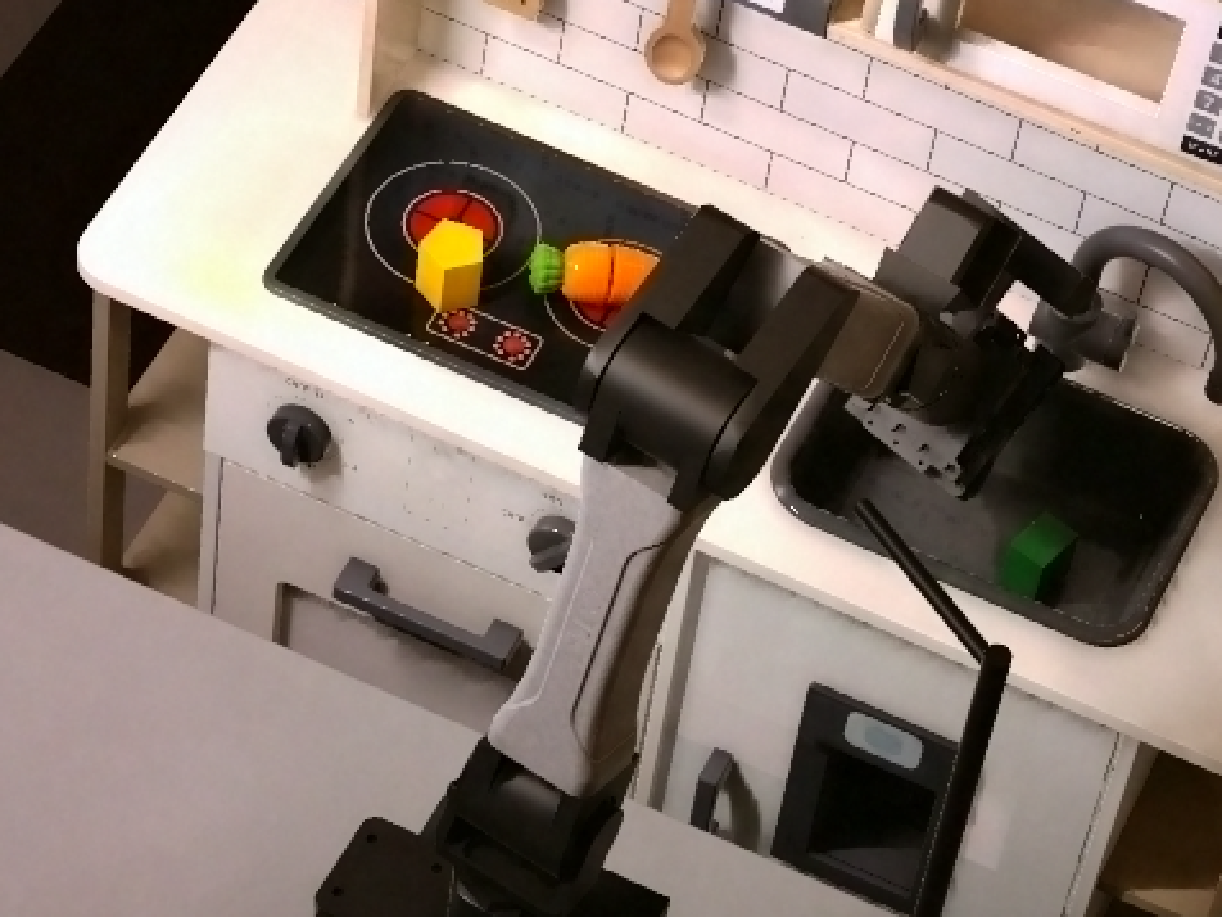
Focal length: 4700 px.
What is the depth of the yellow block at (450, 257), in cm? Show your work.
Real size ~ 5.6 cm
Opposite edges: (445, 313), (454, 221)
Size in the image = sqrt((454 - 445)**2 + (313 - 221)**2) = 92 px
Distance = focal length * real size / size in the image = 4700 * 5.6 / 92 = 286.1 cm
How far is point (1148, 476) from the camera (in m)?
2.867
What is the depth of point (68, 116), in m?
3.636
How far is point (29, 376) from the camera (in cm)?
347.4
